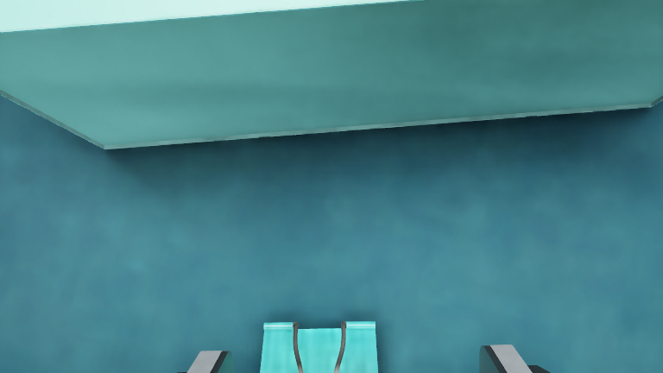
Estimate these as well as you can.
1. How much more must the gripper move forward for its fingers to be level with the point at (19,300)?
about 1.4 in
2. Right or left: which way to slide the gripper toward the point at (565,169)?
right
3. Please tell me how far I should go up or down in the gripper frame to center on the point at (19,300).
0.4 in up
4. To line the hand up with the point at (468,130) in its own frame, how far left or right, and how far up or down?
1.3 in to the right, then 2.3 in up
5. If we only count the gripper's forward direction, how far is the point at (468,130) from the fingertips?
about 1.9 in
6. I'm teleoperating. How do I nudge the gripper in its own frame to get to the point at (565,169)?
2.4 in to the right, then 1.9 in up, then 1.8 in forward
